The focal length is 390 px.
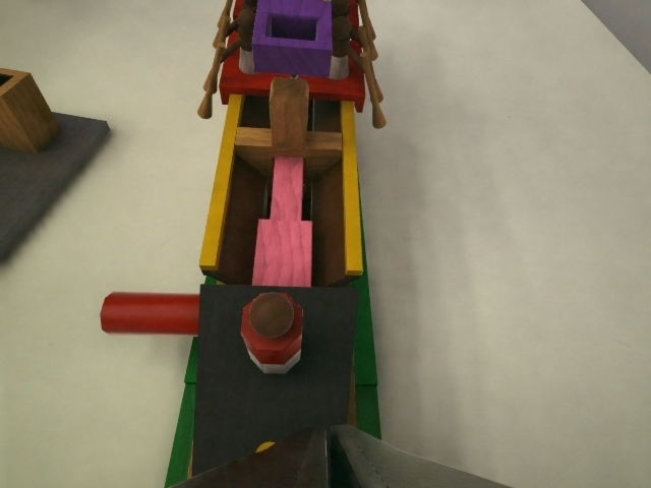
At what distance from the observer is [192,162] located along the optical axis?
270mm

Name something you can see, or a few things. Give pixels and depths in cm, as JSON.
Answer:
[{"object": "red rod", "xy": [113, 316], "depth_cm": 14.7}, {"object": "wooden bracket", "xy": [278, 138], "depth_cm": 15.3}]

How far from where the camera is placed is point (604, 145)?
1.046ft

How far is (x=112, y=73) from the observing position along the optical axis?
1.078 ft

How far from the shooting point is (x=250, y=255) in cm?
15.0

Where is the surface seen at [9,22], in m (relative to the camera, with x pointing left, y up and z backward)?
(0.300, 0.210, -0.368)

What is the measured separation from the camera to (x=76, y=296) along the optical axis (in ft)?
0.661

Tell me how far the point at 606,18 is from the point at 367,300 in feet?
1.786

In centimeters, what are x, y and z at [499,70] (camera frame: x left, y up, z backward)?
(-17.3, 17.2, -38.3)

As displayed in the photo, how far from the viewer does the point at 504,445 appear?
0.568 ft

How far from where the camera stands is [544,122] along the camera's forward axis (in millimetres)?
333

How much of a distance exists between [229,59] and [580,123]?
12.22 inches

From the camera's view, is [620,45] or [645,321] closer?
[645,321]

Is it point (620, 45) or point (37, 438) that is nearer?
point (37, 438)

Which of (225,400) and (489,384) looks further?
(489,384)

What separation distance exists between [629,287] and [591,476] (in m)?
0.119

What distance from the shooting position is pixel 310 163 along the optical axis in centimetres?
16.5

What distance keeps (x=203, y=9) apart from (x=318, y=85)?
0.330m
